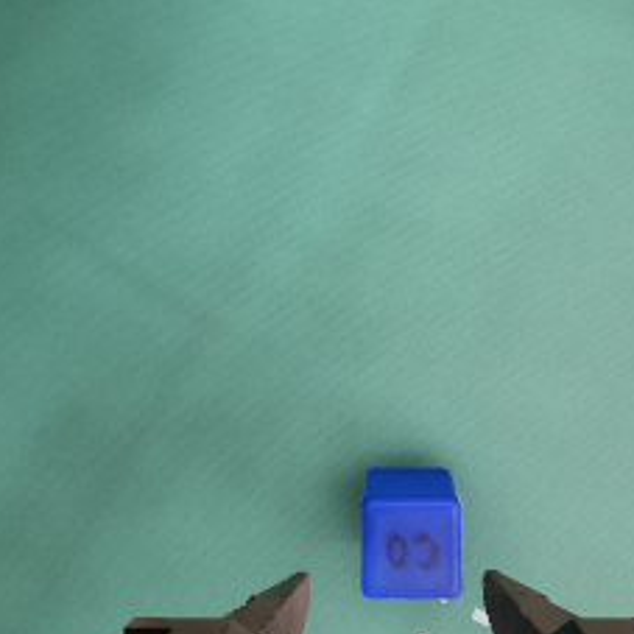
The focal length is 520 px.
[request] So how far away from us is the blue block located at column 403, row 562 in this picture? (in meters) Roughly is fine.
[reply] 0.20 m
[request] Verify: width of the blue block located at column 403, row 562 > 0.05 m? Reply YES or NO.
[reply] NO
